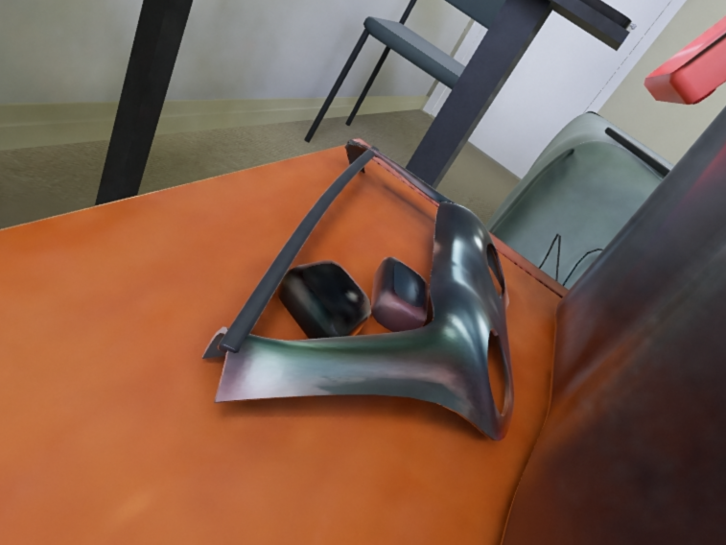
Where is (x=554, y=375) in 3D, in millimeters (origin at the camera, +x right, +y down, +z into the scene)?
(65, 34, 147)

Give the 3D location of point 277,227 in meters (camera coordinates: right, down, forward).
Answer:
(-0.027, -0.015, 0.146)

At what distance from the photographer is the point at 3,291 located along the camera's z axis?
0.295 feet

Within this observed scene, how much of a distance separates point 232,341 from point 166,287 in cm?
3.0

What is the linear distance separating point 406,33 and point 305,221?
63.71 inches

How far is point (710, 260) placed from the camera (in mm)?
93

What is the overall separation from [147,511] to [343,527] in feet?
0.109

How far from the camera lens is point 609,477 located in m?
0.068

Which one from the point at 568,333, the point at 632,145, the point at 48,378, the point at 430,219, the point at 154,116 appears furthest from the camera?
the point at 154,116

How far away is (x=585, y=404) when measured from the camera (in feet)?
0.325

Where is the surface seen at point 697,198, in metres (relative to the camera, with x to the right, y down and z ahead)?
(0.100, -0.022, 0.123)

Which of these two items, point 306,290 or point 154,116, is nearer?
point 306,290

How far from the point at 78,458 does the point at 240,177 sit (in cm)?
10.3

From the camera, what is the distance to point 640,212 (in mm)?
164

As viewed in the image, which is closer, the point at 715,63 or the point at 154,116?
the point at 715,63

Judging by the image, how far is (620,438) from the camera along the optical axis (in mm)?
72

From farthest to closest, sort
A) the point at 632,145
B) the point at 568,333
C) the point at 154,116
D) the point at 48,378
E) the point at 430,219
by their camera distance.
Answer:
the point at 154,116
the point at 632,145
the point at 430,219
the point at 568,333
the point at 48,378

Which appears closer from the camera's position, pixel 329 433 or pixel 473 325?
pixel 329 433

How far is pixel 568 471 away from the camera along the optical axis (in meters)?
0.083

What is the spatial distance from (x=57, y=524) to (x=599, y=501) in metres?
0.078

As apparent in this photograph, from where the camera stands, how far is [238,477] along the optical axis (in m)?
0.084

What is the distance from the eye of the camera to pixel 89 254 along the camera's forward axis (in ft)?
0.344

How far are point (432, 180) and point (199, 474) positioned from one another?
0.509 metres
